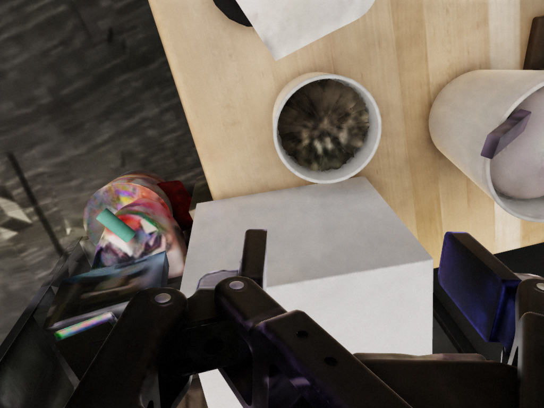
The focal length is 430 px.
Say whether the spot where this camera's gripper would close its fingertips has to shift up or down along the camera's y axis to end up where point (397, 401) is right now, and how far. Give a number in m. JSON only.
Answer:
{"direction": "down", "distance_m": 0.017}

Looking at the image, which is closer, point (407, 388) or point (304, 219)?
point (407, 388)

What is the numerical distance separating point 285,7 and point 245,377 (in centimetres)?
15.9

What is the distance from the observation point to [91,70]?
1.295m

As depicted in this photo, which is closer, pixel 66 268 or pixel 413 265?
pixel 413 265

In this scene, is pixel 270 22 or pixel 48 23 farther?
pixel 48 23

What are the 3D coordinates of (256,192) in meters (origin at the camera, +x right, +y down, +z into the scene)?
(-0.015, -0.011, 0.401)

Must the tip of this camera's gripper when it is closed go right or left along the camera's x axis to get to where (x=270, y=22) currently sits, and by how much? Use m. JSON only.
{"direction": "left", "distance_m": 0.031}

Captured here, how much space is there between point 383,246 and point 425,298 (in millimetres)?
41

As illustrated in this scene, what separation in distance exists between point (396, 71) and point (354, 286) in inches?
7.86

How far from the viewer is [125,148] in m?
1.401

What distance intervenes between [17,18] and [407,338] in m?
1.382

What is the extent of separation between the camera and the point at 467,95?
1.052ft

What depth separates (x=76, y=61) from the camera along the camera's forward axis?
128.1 cm

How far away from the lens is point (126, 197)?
1.265m

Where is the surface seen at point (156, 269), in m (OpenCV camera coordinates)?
(-0.285, 0.162, 1.071)

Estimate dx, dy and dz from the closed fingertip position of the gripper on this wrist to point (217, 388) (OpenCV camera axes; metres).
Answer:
(-0.067, 0.108, 0.122)

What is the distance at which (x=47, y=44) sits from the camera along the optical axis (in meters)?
1.256

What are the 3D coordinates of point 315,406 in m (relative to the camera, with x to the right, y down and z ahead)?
(0.008, 0.036, 0.077)

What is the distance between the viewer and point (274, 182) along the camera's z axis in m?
0.398

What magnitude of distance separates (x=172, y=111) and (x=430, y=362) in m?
1.359

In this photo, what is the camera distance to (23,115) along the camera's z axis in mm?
1332

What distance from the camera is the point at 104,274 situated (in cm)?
110.4

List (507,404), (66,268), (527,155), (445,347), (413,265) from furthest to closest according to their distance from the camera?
(66,268)
(445,347)
(527,155)
(413,265)
(507,404)

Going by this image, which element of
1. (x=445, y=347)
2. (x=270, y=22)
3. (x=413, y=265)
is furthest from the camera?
(x=445, y=347)

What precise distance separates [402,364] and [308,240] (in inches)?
8.47

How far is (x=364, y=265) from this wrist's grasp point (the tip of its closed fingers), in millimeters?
106
